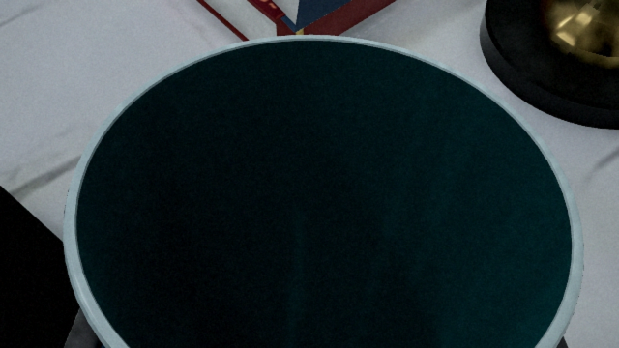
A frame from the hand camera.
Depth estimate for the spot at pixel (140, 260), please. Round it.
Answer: 14 cm
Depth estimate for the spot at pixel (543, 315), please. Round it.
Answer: 10 cm
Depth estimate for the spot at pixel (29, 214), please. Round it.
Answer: 29 cm
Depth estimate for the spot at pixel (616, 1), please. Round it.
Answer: 36 cm
